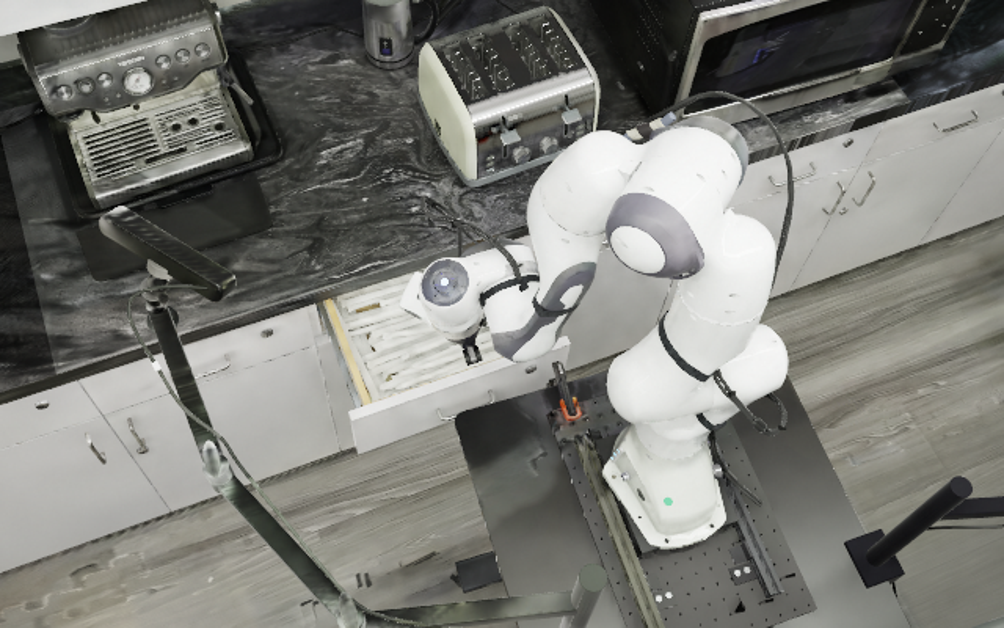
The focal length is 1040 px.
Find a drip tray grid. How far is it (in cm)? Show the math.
Location: (178, 120)
Edges: (83, 158), (228, 111)
Apparent span = √((228 − 83)² + (158 − 111)²) = 152 px
True span ≈ 26.9 cm
Distance = focal length × true span ÷ apparent span = 1040 × 26.9 ÷ 152 = 184.1 cm
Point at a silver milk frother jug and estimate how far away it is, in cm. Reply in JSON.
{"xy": [389, 36], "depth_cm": 200.5}
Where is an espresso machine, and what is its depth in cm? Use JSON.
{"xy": [126, 74], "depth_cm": 164.9}
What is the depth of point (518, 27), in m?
1.941
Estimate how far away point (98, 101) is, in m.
1.659
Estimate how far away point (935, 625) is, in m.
2.463
